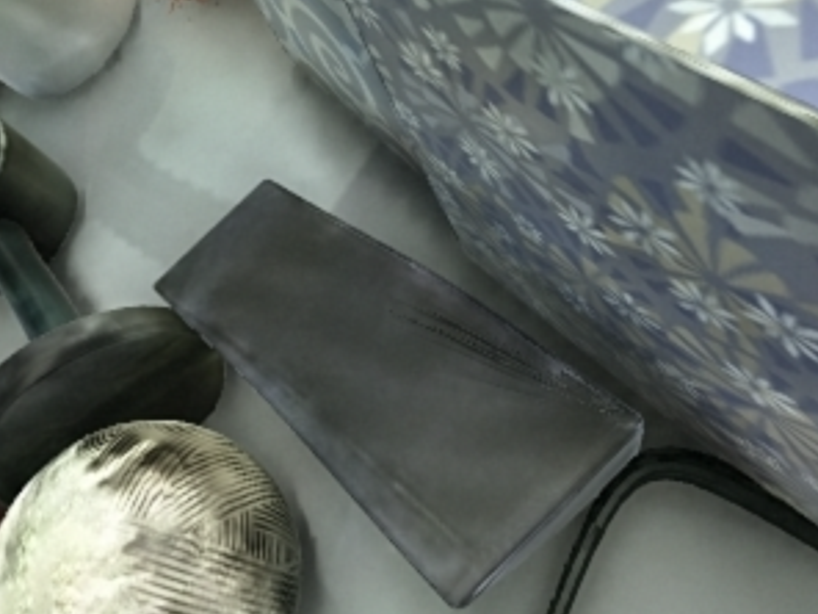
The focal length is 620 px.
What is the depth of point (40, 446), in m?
0.175
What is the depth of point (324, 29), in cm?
17.6
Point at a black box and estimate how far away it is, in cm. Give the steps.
Pixel: (366, 333)
Opposite edges: (312, 451), (469, 295)
Apparent span = √((469 - 312)² + (451 - 295)²) = 221 px
Physical span ≈ 5.2 cm
Depth = focal length × physical span / apparent span = 620 × 5.2 / 221 = 14.6 cm
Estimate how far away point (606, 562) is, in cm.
15.7
